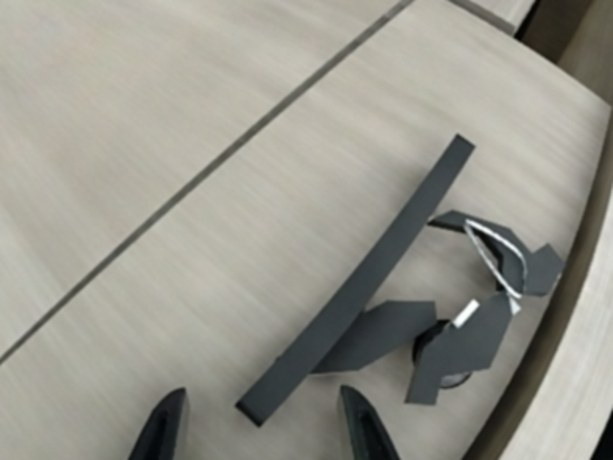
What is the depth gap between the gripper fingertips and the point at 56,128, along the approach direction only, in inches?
3.6 inches along the approach axis.
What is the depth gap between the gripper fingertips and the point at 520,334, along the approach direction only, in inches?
0.8 inches along the approach axis.
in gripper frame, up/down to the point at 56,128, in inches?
Roughly 1.6 inches up.
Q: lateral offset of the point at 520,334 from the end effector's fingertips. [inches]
Just about 3.3 inches to the right.
